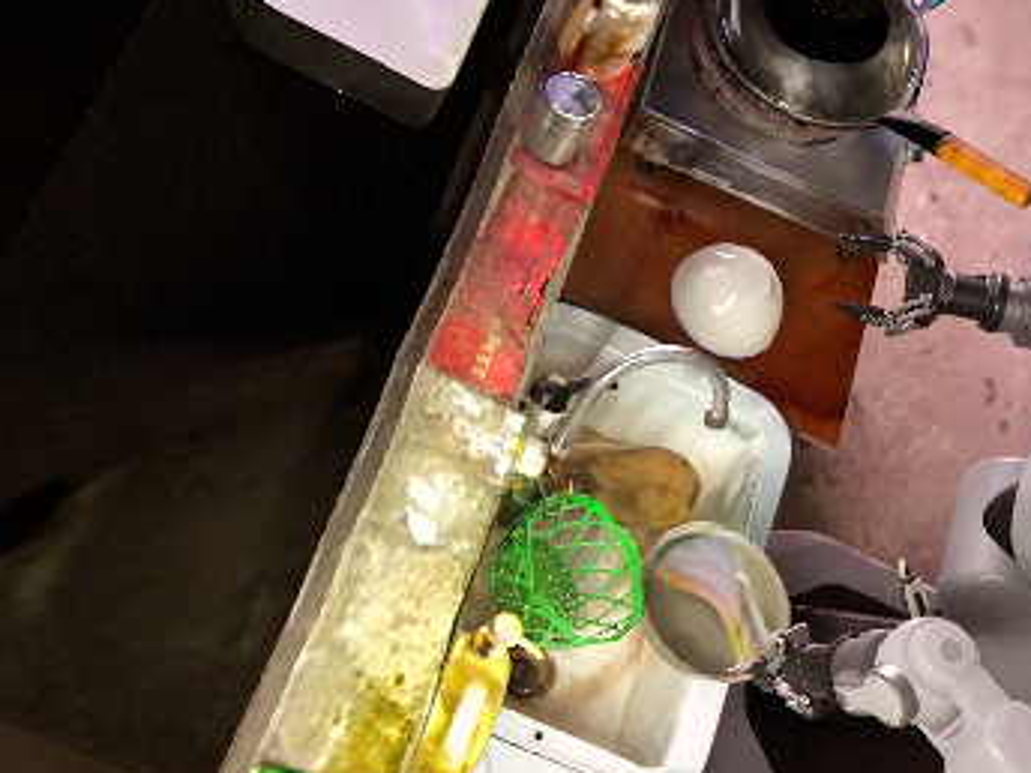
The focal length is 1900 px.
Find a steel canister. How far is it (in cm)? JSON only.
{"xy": [552, 118], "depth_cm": 175.6}
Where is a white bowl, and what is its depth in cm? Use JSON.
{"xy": [708, 280], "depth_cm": 223.3}
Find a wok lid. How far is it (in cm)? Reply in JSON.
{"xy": [810, 10], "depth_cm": 224.9}
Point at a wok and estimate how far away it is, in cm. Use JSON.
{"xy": [960, 154], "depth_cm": 220.4}
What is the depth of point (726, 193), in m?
2.372
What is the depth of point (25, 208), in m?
1.589
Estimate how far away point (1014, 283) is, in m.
2.152
